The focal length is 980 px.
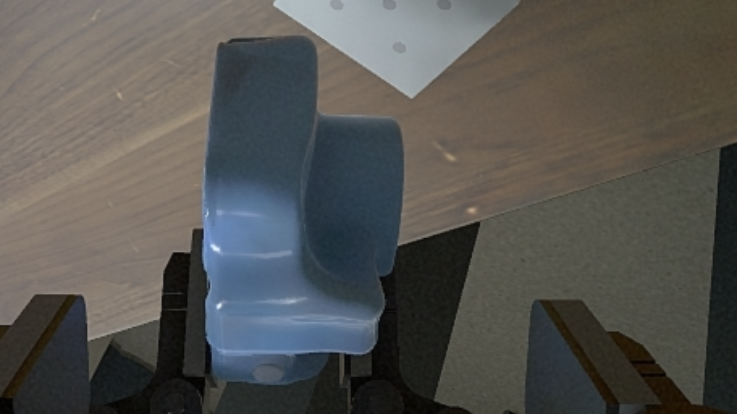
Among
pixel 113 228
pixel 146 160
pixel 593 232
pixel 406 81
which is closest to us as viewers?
pixel 406 81

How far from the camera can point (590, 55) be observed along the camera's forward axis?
343 mm

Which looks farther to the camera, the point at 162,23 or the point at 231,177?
the point at 162,23

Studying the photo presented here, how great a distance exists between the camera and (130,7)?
1.266ft

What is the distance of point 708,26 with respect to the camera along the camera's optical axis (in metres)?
0.321

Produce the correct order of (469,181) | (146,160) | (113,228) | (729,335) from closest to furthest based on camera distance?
1. (469,181)
2. (146,160)
3. (113,228)
4. (729,335)

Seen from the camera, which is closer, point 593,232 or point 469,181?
point 469,181

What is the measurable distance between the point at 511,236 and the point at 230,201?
168.7 cm

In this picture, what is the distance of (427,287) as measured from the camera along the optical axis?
0.998m

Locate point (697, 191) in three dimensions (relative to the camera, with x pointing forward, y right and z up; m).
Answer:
(1.622, 0.534, 0.026)

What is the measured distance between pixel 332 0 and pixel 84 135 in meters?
0.219

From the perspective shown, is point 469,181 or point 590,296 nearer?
point 469,181

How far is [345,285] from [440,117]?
199mm

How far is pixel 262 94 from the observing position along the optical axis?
0.641 ft

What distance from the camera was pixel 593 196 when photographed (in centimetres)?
169.8

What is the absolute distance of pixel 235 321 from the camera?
0.199 meters

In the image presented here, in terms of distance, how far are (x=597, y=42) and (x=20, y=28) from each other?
0.799 feet

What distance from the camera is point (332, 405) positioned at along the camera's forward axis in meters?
0.860

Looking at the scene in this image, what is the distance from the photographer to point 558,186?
399mm

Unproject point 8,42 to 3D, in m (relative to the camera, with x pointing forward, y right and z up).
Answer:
(0.424, -0.160, 0.073)

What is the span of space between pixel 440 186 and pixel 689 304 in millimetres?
1552

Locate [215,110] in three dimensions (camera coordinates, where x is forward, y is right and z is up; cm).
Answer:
(19.2, -3.0, 1.9)
